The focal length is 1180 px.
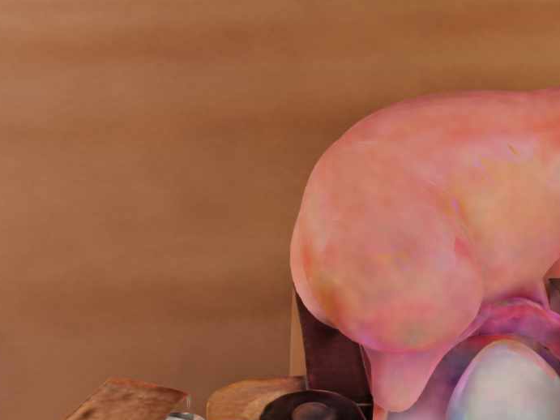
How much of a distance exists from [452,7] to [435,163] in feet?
0.244

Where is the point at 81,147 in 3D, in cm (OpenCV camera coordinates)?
(-3.6, -1.1, 21.3)

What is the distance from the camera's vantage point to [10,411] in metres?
0.231

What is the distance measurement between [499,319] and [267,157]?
7.9 centimetres

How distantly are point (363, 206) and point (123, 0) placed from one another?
0.088 metres

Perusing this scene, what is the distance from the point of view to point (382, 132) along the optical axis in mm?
143

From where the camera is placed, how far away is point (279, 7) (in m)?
0.205

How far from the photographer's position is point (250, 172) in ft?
0.707

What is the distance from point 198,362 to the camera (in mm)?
229

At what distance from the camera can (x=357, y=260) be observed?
12.8cm

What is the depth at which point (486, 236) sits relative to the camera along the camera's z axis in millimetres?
138

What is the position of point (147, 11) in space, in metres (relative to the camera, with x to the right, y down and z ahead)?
(-0.023, -0.034, 0.204)

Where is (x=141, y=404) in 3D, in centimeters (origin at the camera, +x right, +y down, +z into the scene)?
(-1.4, 1.9, 11.6)

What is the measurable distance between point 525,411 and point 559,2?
9.0 cm

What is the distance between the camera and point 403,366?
0.141 m

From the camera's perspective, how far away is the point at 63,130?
0.211 meters
